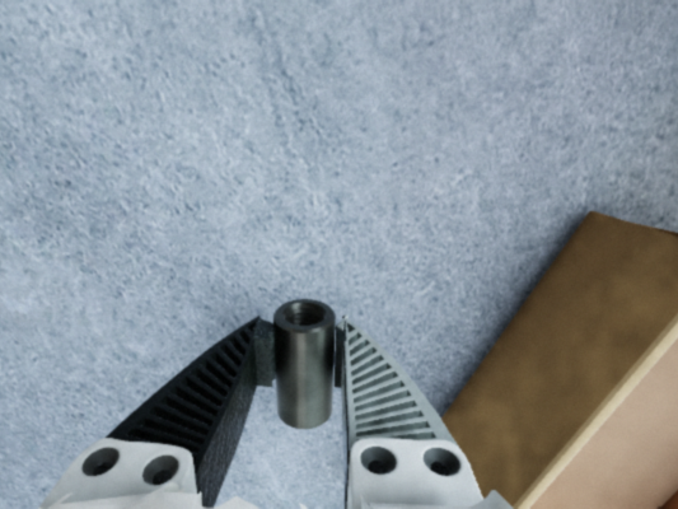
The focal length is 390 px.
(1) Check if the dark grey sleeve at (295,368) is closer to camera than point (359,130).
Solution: Yes
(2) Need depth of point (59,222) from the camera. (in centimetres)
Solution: ~12.8 cm
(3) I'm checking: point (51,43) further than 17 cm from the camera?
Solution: No
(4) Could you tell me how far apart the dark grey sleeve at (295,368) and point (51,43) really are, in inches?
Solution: ~4.8 in
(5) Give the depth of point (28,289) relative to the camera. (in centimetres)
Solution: ~13.4 cm
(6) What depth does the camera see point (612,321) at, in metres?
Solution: ~0.125 m
